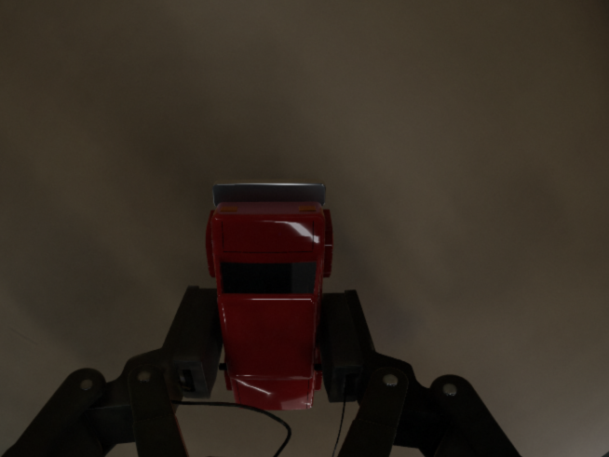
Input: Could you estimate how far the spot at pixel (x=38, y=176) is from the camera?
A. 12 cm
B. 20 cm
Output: B
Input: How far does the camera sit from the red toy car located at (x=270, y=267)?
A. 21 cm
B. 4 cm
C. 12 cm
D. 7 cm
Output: C
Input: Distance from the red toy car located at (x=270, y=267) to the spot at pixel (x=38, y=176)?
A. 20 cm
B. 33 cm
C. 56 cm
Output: A
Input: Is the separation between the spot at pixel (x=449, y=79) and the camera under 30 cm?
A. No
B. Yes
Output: B
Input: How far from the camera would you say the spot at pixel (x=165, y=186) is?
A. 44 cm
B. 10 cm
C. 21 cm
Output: C
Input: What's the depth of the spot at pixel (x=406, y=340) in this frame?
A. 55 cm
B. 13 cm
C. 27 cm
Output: C
